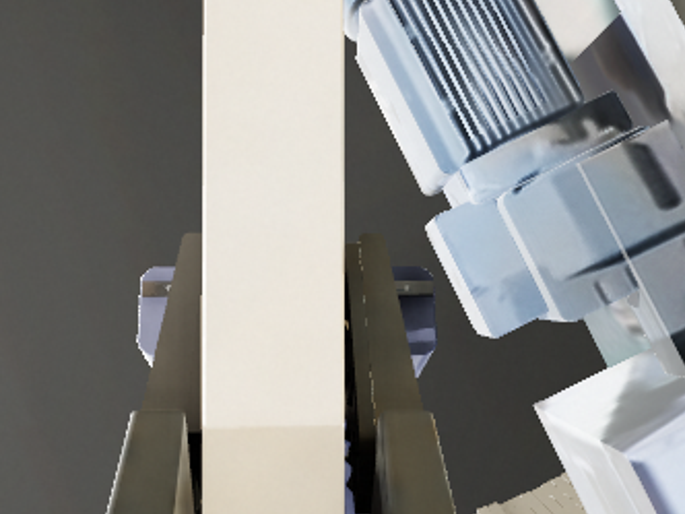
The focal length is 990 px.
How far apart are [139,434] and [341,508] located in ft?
0.078

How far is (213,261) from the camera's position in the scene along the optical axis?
4.34 inches

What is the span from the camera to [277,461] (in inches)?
4.36

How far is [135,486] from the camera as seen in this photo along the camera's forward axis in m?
0.104

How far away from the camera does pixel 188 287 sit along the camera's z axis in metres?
0.135

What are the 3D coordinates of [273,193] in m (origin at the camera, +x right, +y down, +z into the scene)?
(-0.008, -0.007, 0.111)

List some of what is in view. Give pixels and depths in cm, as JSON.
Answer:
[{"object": "pale square wooden board", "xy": [294, 58], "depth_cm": 11.1}]

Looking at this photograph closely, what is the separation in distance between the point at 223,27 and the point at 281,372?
39 millimetres

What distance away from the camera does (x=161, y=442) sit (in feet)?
0.355

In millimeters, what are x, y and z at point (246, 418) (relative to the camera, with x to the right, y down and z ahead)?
(-11, 18, 110)

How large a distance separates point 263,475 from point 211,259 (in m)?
0.025

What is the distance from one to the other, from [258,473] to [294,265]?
0.023m

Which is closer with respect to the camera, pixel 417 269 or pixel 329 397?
pixel 329 397

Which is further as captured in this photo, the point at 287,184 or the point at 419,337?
the point at 419,337

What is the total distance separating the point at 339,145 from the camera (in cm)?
11.1

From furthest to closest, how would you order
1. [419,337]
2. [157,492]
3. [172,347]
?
[419,337], [172,347], [157,492]

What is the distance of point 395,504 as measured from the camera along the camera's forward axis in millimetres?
103

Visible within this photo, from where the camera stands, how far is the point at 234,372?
0.110 m
